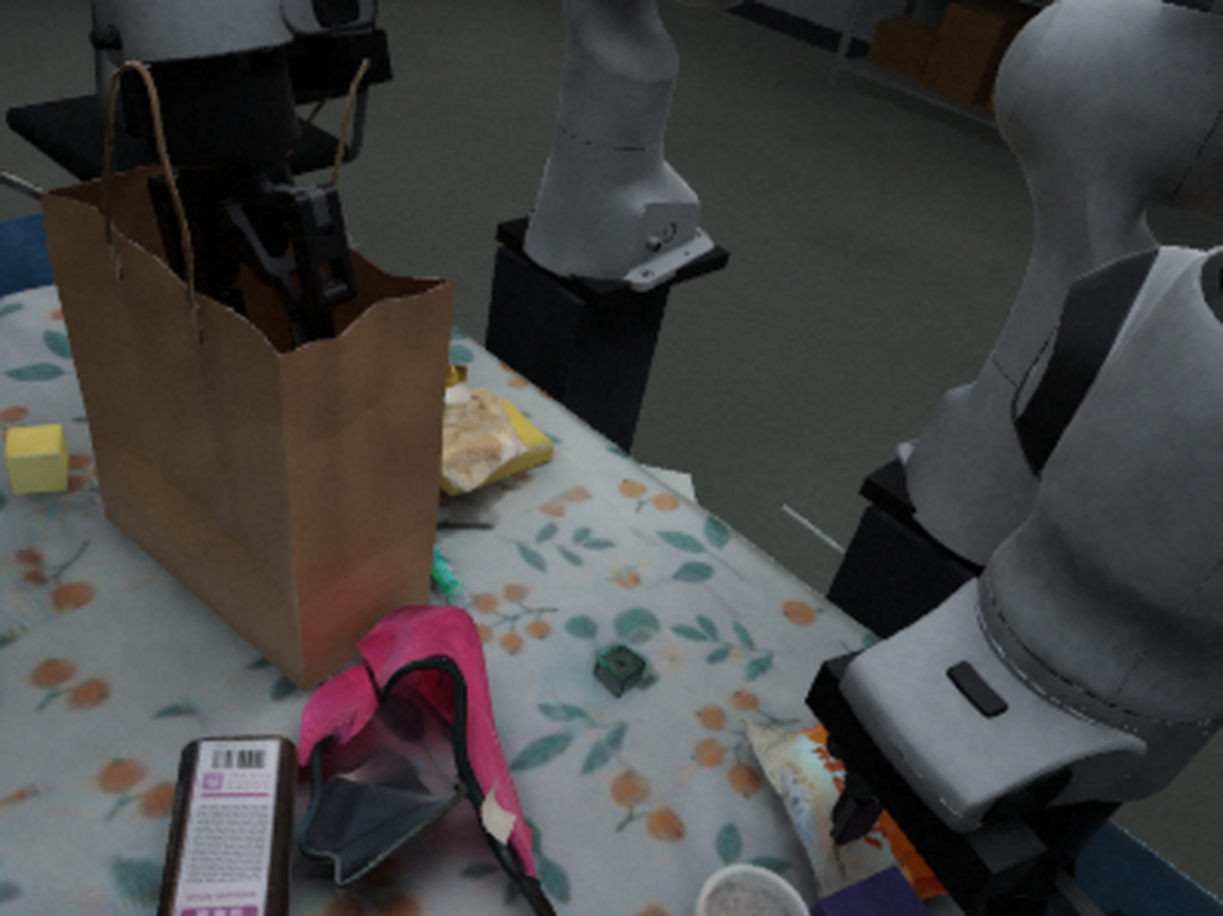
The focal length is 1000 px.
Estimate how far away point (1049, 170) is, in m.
0.645
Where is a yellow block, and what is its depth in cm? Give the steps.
Pixel: (35, 465)
Opposite edges: (36, 427), (36, 491)
Apparent size = 491 - 427 = 64 px
Real size ~ 4.6 cm
Distance = focal length * real size / apparent size = 1000 * 4.6 / 64 = 71.9 cm
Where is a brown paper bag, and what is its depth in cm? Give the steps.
Pixel: (293, 551)
Opposite edges: (49, 258), (436, 526)
Apparent size = sqrt((436 - 49)**2 + (526 - 258)**2) = 471 px
Real size ~ 27.2 cm
Distance = focal length * real size / apparent size = 1000 * 27.2 / 471 = 57.7 cm
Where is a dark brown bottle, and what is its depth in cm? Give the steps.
Pixel: (225, 782)
Opposite edges: (169, 830), (294, 836)
Apparent size = sqrt((294 - 169)**2 + (836 - 830)**2) = 125 px
Real size ~ 6.1 cm
Distance = focal length * real size / apparent size = 1000 * 6.1 / 125 = 48.8 cm
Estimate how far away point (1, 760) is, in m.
0.553
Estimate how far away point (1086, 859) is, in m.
0.595
